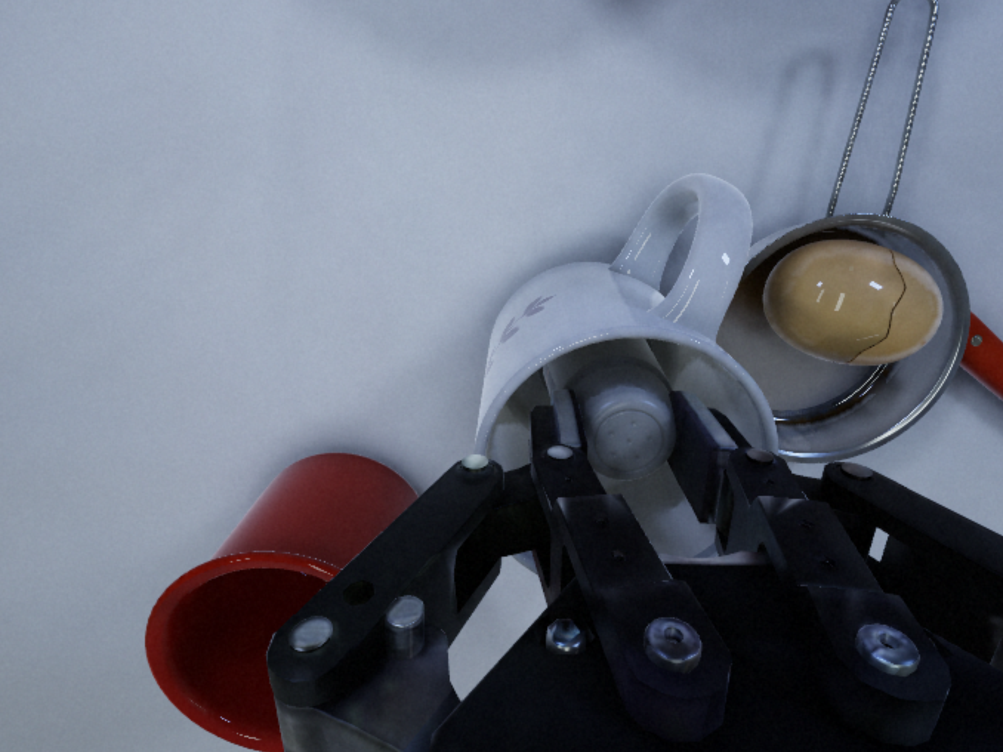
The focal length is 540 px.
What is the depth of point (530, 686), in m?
0.069
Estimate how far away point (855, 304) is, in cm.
18.1
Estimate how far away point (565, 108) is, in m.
0.203
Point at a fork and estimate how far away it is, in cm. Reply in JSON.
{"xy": [985, 358], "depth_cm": 22.3}
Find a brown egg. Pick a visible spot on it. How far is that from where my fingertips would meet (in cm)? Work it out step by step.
Where the fingertips would meet: at (617, 418), depth ≈ 16.7 cm
Brown egg: at (926, 299), depth ≈ 18.4 cm
Forward = object depth - fingertip depth = 18.4 - 16.7 = 1.7 cm
Right of the fingertips ≈ 10.8 cm
Down from the fingertips ≈ -3.8 cm
Straight-line distance = √(forward² + right² + down²) = √(1.7² + 10.8² + (-3.8)²) = 11.6 cm
